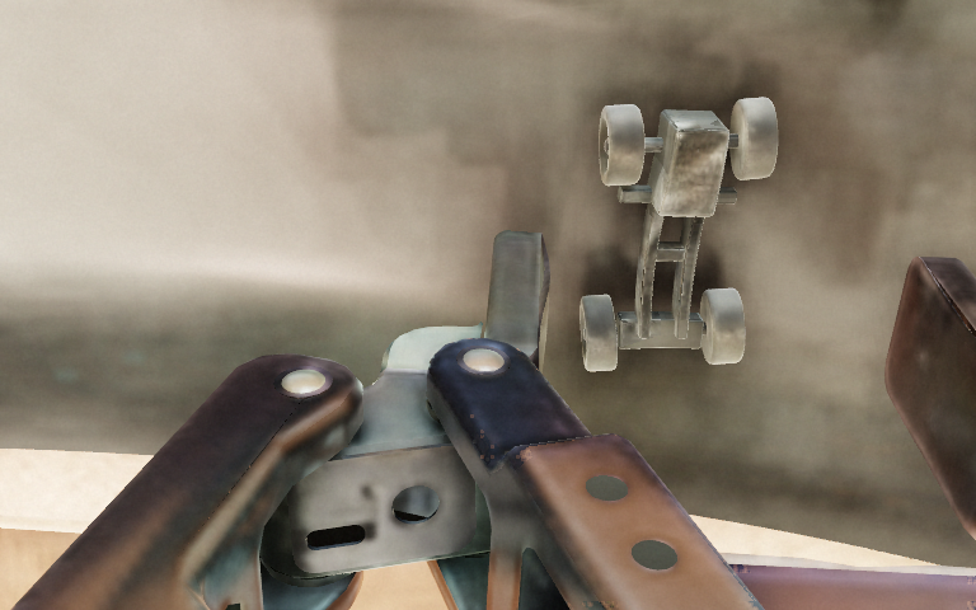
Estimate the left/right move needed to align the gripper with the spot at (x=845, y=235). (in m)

right 0.022 meters

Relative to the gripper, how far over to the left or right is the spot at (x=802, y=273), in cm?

right 1.6 centimeters

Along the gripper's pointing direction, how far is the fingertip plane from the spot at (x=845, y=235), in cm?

1.3 centimeters

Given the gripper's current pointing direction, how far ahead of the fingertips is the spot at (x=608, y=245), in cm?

1.2 centimeters

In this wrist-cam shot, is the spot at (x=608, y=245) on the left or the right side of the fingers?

left

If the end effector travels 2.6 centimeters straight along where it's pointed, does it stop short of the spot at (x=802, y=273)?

no

